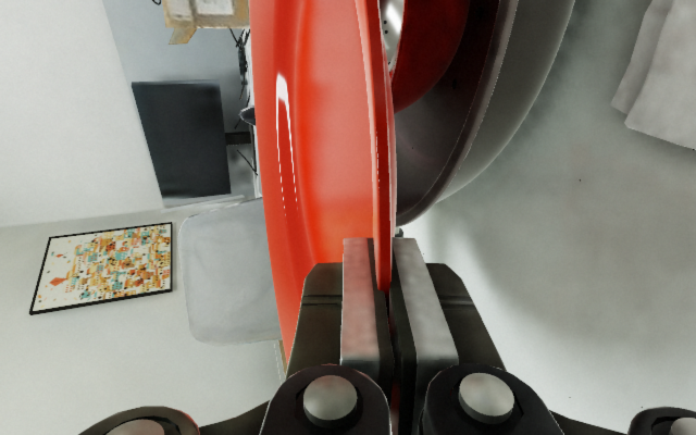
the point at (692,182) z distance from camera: 5.4 inches.
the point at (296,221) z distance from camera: 10.4 inches.
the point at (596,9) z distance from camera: 6.4 inches.
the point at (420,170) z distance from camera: 12.2 inches.
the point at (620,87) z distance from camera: 5.5 inches.
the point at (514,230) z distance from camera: 9.0 inches.
